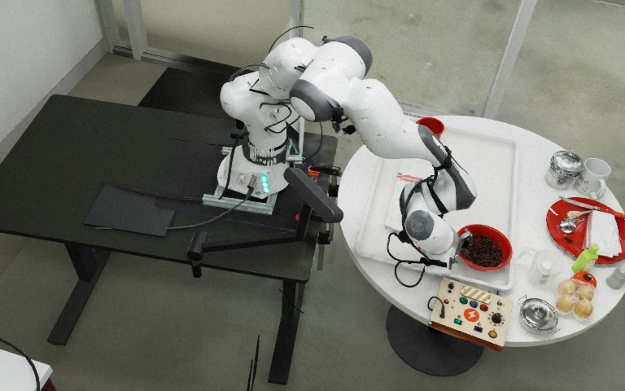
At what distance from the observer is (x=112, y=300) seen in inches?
96.21

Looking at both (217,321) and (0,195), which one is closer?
(0,195)

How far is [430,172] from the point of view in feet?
6.46

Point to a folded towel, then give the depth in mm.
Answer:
(604,235), 1791 mm

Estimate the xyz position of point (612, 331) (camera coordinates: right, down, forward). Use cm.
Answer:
(122.4, 55.7, 246.5)

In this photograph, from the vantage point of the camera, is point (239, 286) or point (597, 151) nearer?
point (239, 286)

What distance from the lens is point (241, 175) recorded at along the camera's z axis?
5.857ft

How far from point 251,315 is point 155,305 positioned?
39.1cm

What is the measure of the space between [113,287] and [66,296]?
0.18m

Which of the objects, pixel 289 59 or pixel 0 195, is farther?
pixel 0 195

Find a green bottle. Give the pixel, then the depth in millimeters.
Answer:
[586,265], 1697 millimeters

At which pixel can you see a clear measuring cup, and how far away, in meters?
[558, 267], 1.679 meters

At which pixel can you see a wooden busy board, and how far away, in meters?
(484,314), 1.598 meters

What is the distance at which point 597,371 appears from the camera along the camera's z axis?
2.34m

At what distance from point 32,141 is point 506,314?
1.56 m

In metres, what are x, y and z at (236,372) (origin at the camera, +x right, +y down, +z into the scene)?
(-0.285, 0.663, 2.262)

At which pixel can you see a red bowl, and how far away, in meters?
(491,233), 1.762 meters

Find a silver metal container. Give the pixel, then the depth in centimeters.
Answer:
(559, 181), 193.5 centimeters

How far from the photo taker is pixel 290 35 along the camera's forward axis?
310.5 centimetres

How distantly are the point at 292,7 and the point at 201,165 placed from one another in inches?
53.98

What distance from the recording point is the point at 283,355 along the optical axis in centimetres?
224.3

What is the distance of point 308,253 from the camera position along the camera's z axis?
172.7 centimetres

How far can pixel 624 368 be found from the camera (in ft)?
7.73
